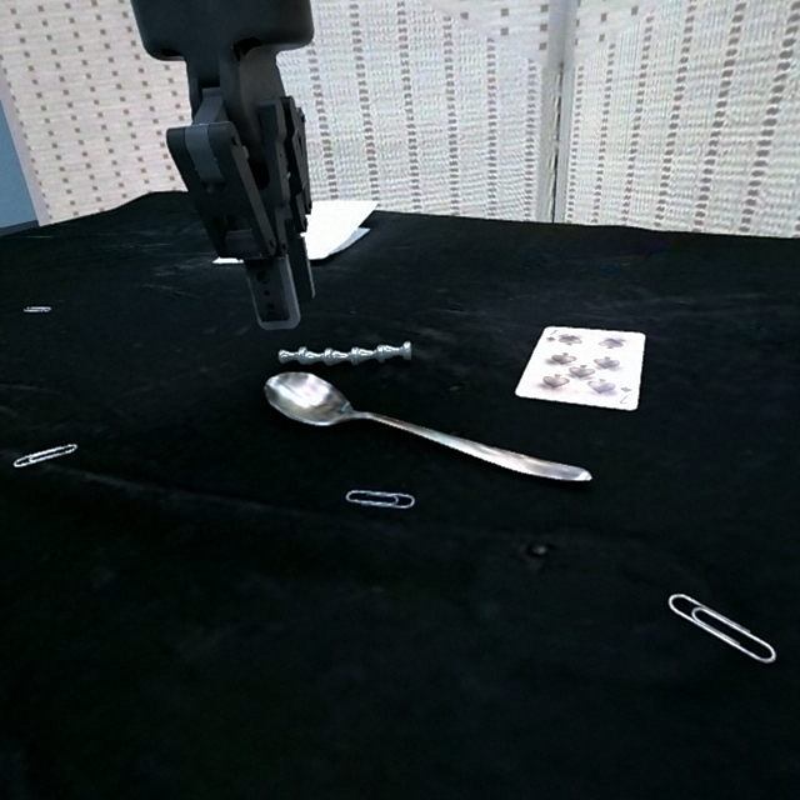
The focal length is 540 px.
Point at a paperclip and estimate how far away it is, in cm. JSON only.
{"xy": [716, 616], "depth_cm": 15.3}
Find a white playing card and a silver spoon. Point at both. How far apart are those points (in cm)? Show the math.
White playing card: at (586, 366), depth ≈ 28.4 cm
Silver spoon: at (314, 404), depth ≈ 27.7 cm
Difference in the image plane ≈ 14.5 cm
Depth difference = 28.4 - 27.7 = 0.7 cm
Distance = √(difference in the image plane² + depth difference²) = √(14.5² + 0.7²) = 14.5 cm
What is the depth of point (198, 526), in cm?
20.9
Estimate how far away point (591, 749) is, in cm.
12.8
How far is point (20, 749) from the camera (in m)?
0.142
